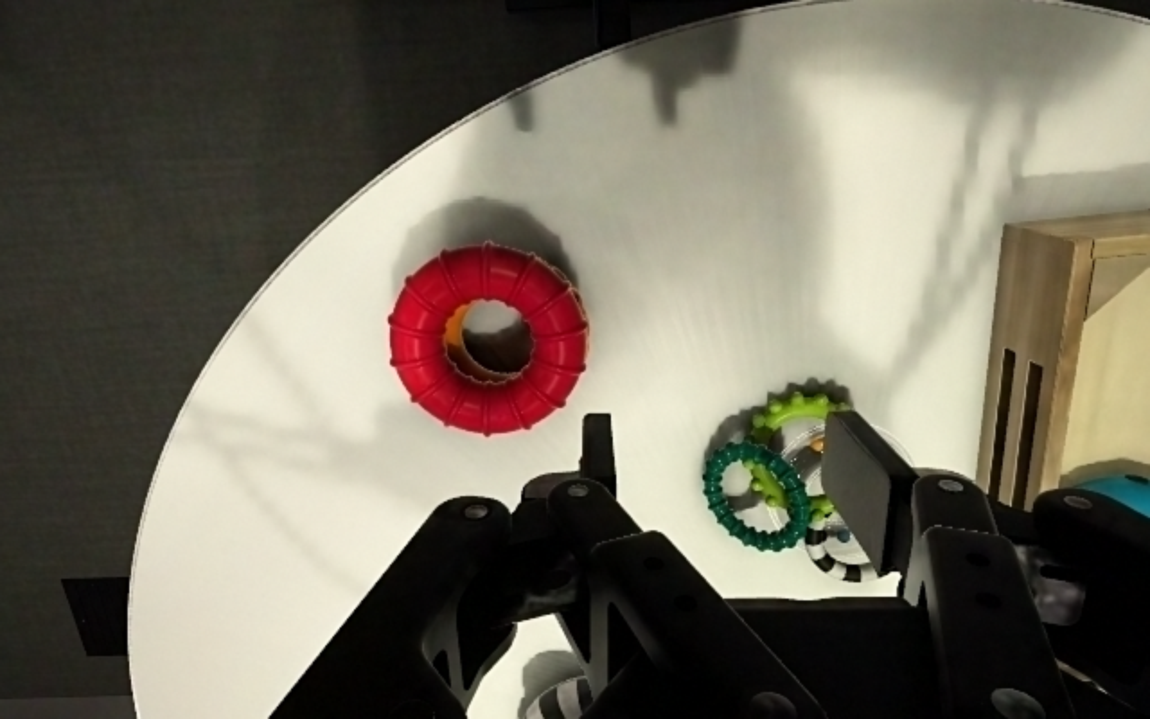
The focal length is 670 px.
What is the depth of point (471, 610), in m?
0.12
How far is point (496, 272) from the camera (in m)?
0.30
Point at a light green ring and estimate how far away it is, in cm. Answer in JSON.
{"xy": [757, 435], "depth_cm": 36.4}
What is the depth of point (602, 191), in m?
0.33
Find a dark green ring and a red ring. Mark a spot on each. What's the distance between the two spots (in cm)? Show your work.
Dark green ring: at (714, 468), depth ≈ 37.0 cm
Red ring: at (545, 381), depth ≈ 31.4 cm
Offset across the image ≈ 10.4 cm
Depth offset = 37.0 - 31.4 = 5.6 cm
Total distance = √(offset across the image² + depth offset²) = √(10.4² + 5.6²) = 11.8 cm
